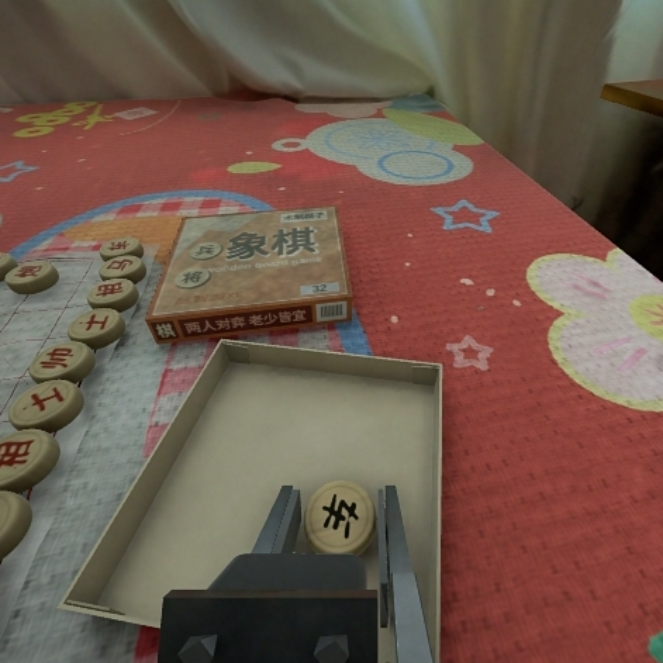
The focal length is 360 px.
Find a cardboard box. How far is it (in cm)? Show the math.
Position in the image: (240, 255)
Edge pixels: (159, 282), (346, 259)
Size in the image = sqrt((346 - 159)^2 + (282 - 259)^2) = 188 px
Real size: about 12.2 cm
Depth = focal length * real size / size in the image = 360 * 12.2 / 188 = 23.4 cm
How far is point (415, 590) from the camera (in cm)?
9.3
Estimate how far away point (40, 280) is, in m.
0.246
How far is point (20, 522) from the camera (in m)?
0.140
